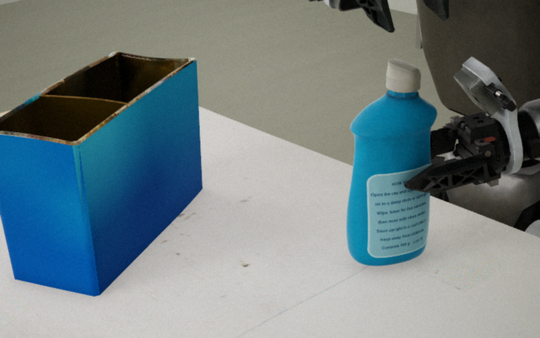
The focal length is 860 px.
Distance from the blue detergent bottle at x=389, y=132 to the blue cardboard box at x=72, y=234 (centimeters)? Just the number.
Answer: 31.0
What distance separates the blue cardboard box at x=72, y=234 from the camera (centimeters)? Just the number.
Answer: 80.5
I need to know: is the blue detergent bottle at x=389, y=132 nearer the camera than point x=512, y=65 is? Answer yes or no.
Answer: Yes
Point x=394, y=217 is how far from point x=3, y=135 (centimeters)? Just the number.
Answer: 37.4
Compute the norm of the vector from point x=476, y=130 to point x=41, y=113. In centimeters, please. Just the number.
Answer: 43.6
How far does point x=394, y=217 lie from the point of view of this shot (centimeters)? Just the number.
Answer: 83.3
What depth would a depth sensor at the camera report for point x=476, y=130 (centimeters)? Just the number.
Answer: 82.5
